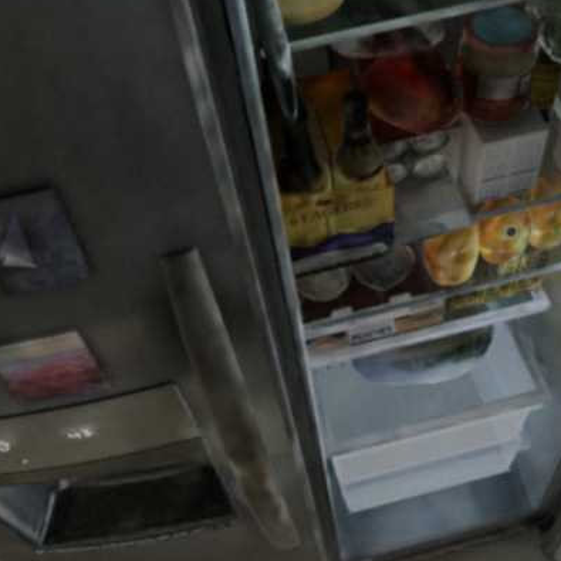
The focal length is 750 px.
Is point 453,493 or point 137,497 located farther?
point 453,493

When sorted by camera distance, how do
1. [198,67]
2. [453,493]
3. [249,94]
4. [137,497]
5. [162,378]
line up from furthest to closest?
1. [453,493]
2. [137,497]
3. [162,378]
4. [249,94]
5. [198,67]

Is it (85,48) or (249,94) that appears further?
(249,94)

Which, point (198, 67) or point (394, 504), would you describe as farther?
point (394, 504)

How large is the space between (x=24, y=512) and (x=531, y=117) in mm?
736

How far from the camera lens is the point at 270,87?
829mm

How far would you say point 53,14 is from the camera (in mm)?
326

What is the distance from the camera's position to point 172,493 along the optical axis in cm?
94.1

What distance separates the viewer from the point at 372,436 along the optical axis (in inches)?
52.22

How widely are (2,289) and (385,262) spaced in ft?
2.013

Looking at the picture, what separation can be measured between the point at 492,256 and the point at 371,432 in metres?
0.443

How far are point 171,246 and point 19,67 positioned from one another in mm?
163

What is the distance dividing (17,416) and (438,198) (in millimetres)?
557

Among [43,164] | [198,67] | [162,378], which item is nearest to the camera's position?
[198,67]

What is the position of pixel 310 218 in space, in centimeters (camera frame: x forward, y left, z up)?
(80.8, -3.2, 6.8)

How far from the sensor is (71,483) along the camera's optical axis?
0.962 metres

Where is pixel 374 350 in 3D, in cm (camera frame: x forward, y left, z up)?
(122.3, -15.2, -11.2)

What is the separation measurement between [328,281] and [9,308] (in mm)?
584

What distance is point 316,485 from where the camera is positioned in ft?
4.036

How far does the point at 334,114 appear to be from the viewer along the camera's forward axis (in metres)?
0.944

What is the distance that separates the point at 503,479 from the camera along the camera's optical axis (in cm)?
170.5

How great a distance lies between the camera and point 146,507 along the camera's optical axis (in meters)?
0.935

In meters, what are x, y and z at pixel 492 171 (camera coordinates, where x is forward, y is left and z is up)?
(0.878, -0.253, 0.131)
